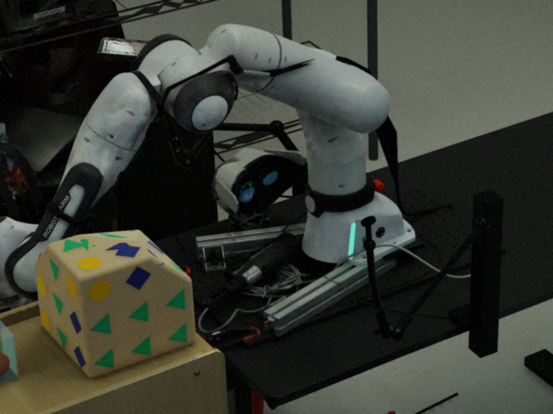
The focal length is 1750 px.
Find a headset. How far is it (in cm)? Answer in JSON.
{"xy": [257, 188], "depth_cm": 348.0}
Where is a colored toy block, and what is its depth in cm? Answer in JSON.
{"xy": [125, 292], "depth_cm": 253.9}
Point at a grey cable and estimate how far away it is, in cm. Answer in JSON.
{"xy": [277, 283], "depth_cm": 334.1}
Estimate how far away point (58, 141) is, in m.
4.434
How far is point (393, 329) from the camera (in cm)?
304.2
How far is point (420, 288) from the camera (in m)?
3.353
